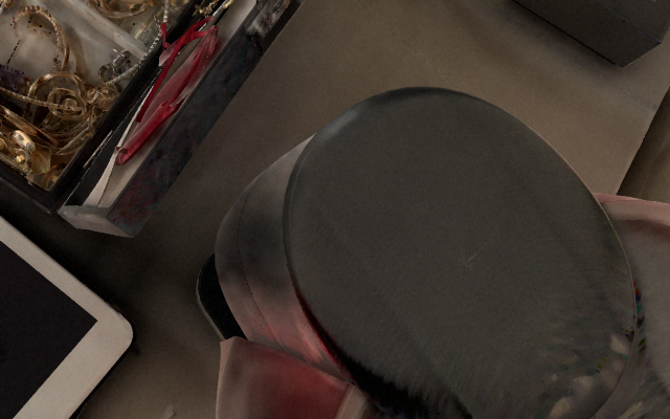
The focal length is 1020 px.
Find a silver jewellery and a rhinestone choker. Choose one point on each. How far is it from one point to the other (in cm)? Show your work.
Silver jewellery: at (124, 57), depth ≈ 54.2 cm
Rhinestone choker: at (119, 79), depth ≈ 53.2 cm
Difference across the image ≈ 1.3 cm
Depth difference = 54.2 - 53.2 = 1.0 cm
Distance = √(difference across the image² + depth difference²) = √(1.3² + 1.0²) = 1.6 cm
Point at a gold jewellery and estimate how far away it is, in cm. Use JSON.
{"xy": [37, 163], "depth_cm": 52.3}
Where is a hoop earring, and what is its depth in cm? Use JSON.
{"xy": [63, 37], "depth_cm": 54.2}
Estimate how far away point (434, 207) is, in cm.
26.8
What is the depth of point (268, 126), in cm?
56.9
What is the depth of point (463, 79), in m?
0.593
